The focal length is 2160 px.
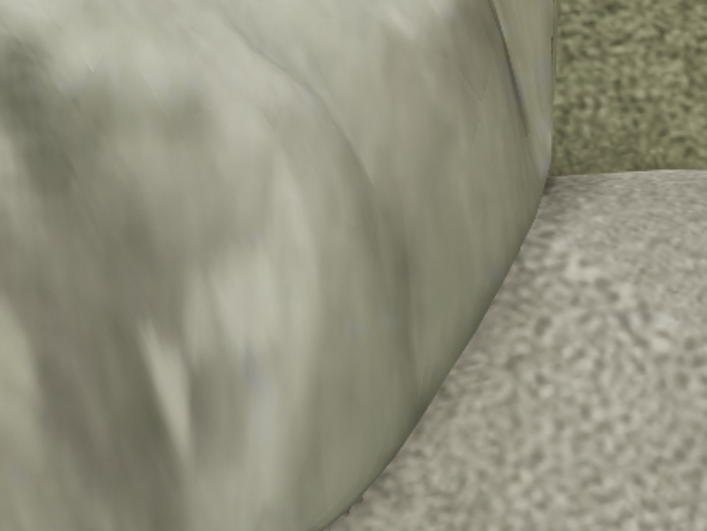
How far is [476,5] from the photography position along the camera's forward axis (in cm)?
45.5

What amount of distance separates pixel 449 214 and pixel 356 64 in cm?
5.0

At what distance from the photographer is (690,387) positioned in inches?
18.61

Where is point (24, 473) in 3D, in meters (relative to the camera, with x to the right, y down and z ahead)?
(-0.059, 0.037, 0.384)

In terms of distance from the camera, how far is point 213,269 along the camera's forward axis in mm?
399

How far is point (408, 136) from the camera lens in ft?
1.419

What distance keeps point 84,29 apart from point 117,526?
100mm

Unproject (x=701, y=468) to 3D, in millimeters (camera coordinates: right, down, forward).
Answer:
(74, 43, 461)

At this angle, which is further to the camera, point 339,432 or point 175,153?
point 339,432

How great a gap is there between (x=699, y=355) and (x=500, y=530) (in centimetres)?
6.1

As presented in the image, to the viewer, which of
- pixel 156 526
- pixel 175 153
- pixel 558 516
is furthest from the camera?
pixel 558 516

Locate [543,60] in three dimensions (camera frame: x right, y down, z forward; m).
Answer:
(0.047, -0.050, 0.531)

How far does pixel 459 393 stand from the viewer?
1.562 feet

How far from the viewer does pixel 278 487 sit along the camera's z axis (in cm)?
44.0

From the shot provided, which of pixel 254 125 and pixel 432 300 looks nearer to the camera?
pixel 254 125

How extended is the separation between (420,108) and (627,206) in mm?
101

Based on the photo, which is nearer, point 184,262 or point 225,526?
point 184,262

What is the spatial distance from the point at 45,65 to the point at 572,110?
1.331 ft

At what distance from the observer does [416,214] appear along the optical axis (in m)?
0.443

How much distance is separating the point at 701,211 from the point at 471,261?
7.0cm

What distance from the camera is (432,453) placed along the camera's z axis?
0.468 metres

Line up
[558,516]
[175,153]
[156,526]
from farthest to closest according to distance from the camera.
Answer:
[558,516]
[156,526]
[175,153]

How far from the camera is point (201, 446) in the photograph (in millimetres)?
420
